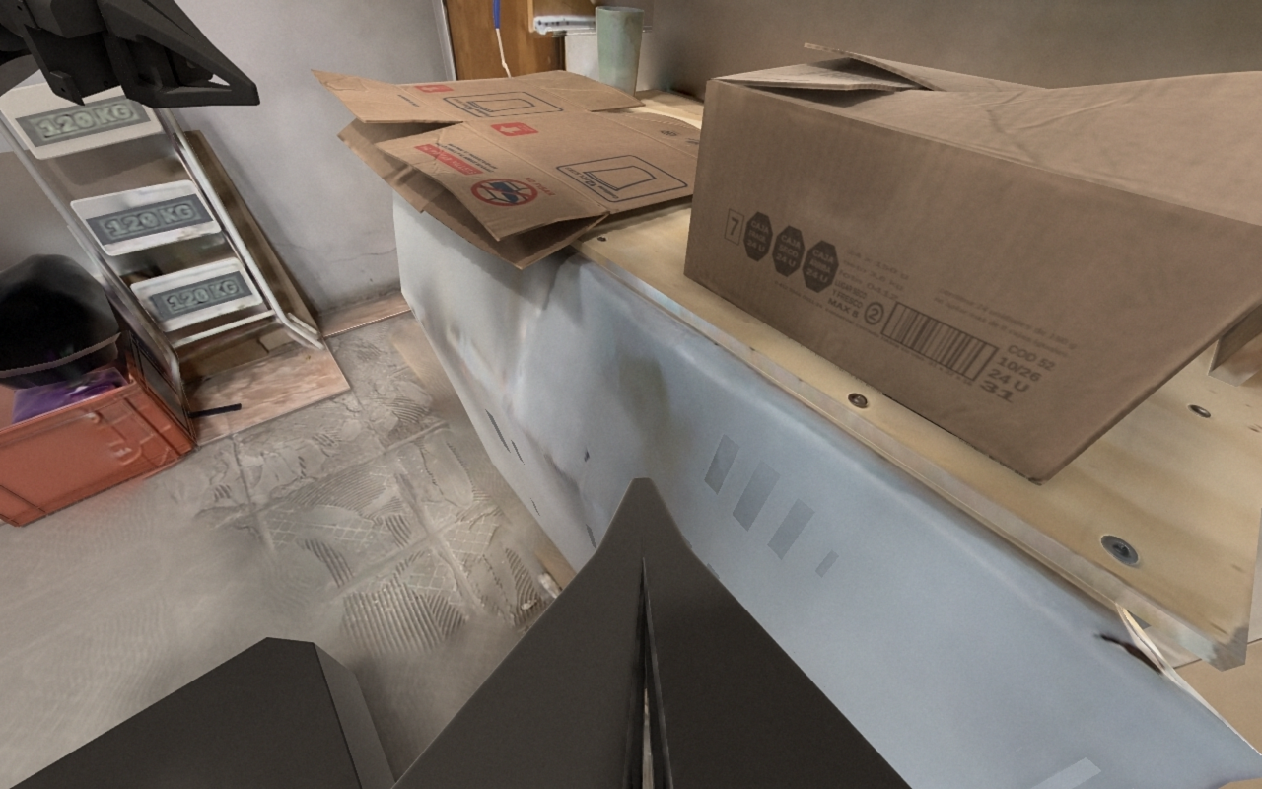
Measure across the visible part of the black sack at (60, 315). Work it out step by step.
Actual span ≈ 31.7 cm
Edge pixels: (60, 254), (60, 381)
Span in the image = 381 − 254 = 127 px
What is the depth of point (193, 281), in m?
1.419
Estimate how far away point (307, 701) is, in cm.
77.2
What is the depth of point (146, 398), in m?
1.260
